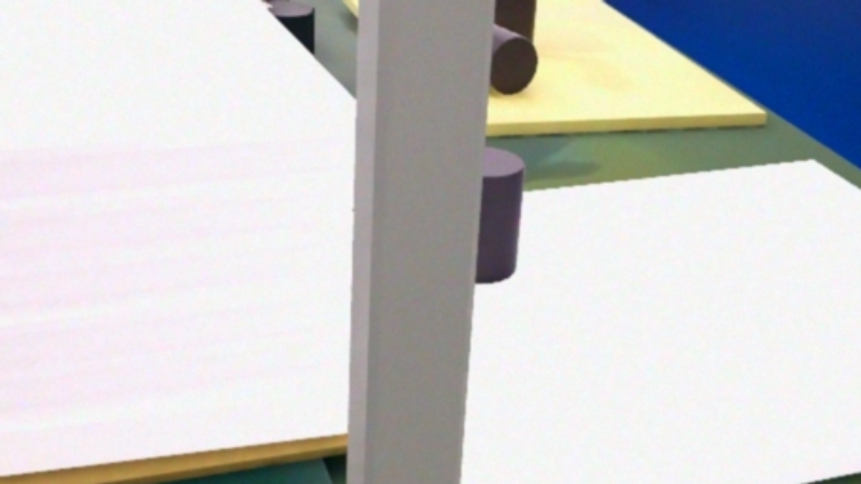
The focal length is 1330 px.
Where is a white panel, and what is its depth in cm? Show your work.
Pixel: (209, 408)
Endpoints: (170, 387), (179, 454)
Span in pixels = sqrt((179 - 170)^2 + (454 - 387)^2) = 68 px
Actual span ≈ 4.6 cm
Depth = focal length * actual span / span in pixels = 1330 * 4.6 / 68 = 90.0 cm
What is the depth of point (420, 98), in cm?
40.1
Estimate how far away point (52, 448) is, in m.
0.869
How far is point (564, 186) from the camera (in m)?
1.416
